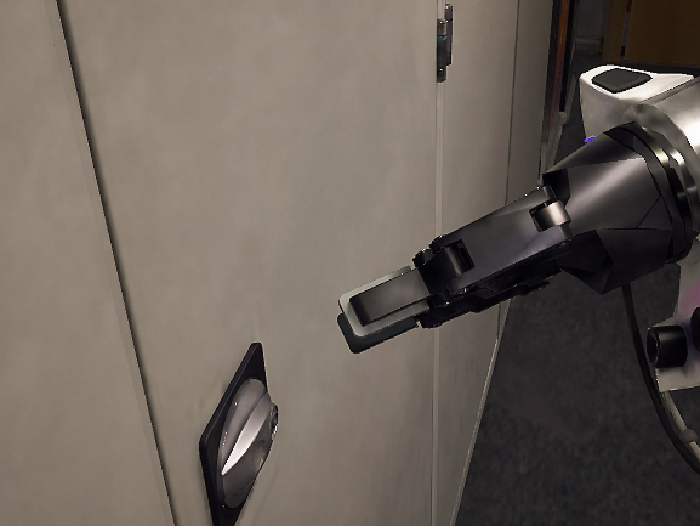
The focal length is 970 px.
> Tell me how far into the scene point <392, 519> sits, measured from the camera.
1107 millimetres.
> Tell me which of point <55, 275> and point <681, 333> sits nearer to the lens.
Point <55, 275>.
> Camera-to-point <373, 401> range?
920 millimetres.
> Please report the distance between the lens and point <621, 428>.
1910 millimetres.
